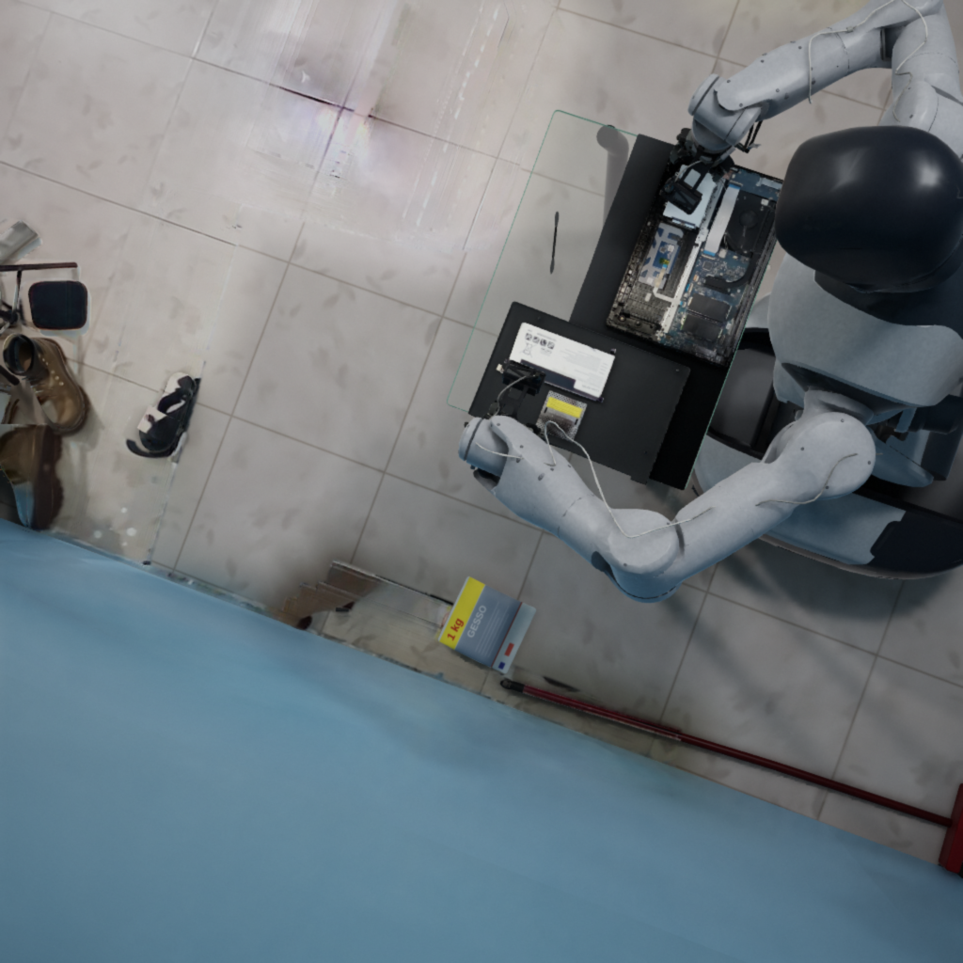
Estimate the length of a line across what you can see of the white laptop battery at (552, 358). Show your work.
Actual span ≈ 19.2 cm
Endpoints: (512, 347), (608, 375)
Apparent span = √((608 − 512)² + (375 − 347)²) = 100 px
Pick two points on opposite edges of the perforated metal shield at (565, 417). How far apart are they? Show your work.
Actual span ≈ 7.7 cm
Endpoints: (542, 408), (580, 423)
Apparent span = √((580 − 542)² + (423 − 408)²) = 41 px
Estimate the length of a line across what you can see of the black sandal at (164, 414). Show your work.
Actual span ≈ 23.0 cm
Endpoints: (147, 449), (185, 374)
Apparent span = √((185 − 147)² + (449 − 374)²) = 84 px
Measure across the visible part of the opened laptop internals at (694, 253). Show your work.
Actual span ≈ 24.6 cm
Endpoints: (640, 233), (761, 279)
Apparent span = √((761 − 640)² + (279 − 233)²) = 129 px
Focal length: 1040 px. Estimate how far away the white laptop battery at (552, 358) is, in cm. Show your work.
Distance from the camera = focal length × actual span / apparent span = 1040 × 19.2 / 100 = 199.7 cm
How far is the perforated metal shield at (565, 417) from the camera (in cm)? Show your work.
Distance from the camera = focal length × actual span / apparent span = 1040 × 7.7 / 41 = 195.3 cm
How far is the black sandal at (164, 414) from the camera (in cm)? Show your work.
Distance from the camera = focal length × actual span / apparent span = 1040 × 23.0 / 84 = 284.8 cm
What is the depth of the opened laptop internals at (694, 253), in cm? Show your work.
Distance from the camera = focal length × actual span / apparent span = 1040 × 24.6 / 129 = 198.3 cm
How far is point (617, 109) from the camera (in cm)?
279.6
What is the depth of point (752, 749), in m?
2.673
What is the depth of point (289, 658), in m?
2.380
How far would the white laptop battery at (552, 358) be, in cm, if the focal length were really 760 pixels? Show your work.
Distance from the camera = focal length × actual span / apparent span = 760 × 19.2 / 100 = 145.9 cm
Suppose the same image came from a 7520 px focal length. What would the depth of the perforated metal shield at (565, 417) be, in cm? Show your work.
Distance from the camera = focal length × actual span / apparent span = 7520 × 7.7 / 41 = 1412.3 cm
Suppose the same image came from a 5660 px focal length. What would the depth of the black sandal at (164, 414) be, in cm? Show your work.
Distance from the camera = focal length × actual span / apparent span = 5660 × 23.0 / 84 = 1549.8 cm
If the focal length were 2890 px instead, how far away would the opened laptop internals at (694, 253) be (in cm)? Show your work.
Distance from the camera = focal length × actual span / apparent span = 2890 × 24.6 / 129 = 551.1 cm
